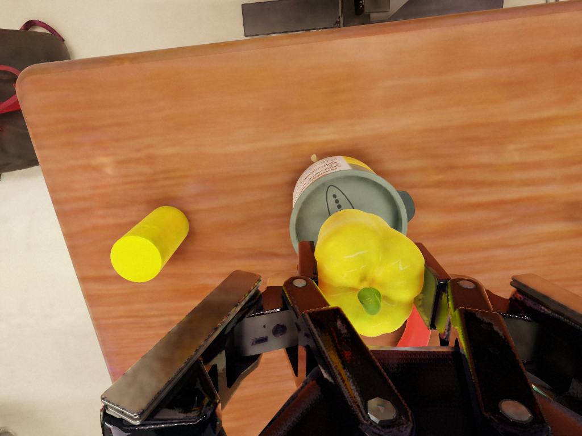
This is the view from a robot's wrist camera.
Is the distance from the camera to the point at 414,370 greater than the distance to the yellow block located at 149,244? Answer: no
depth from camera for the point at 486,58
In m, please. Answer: 0.227 m
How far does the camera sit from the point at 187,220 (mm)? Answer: 263 mm
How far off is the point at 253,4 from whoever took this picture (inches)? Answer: 33.7 in
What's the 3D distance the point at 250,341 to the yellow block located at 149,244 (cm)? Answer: 11.4 cm
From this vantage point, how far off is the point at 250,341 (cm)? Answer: 11.7 cm
